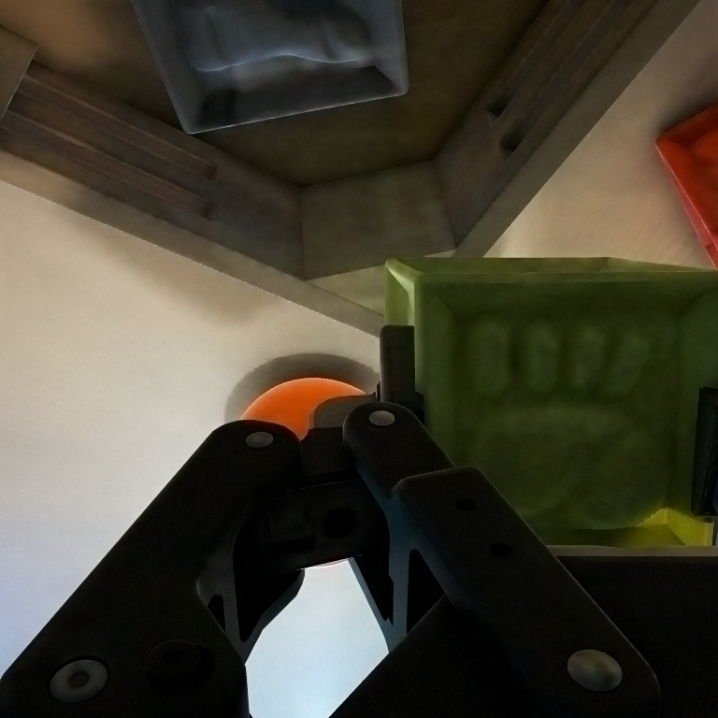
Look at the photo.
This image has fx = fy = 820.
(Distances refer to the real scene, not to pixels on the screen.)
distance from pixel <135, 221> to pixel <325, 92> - 6 centimeters
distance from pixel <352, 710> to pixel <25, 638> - 43 centimeters
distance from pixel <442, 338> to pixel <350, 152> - 14 centimeters
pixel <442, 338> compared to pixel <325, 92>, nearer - Pixel <442, 338>
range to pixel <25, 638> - 45 centimeters
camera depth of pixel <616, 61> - 20 centimeters
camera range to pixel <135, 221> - 21 centimeters
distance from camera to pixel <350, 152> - 26 centimeters
